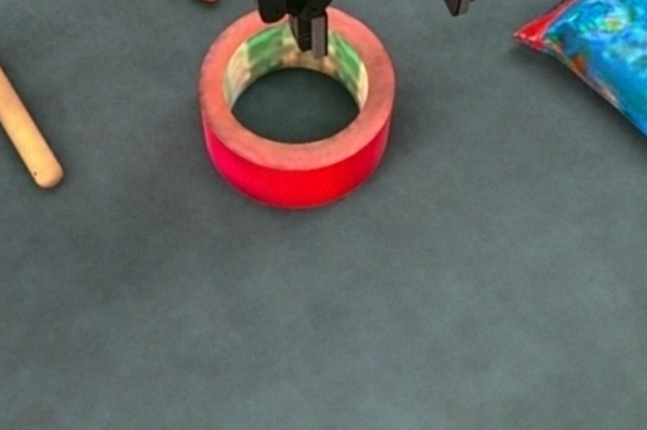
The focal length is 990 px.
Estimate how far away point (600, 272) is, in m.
0.51
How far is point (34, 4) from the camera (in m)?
0.60
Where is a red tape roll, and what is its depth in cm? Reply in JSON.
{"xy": [252, 57], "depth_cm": 54.7}
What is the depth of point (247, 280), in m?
0.51
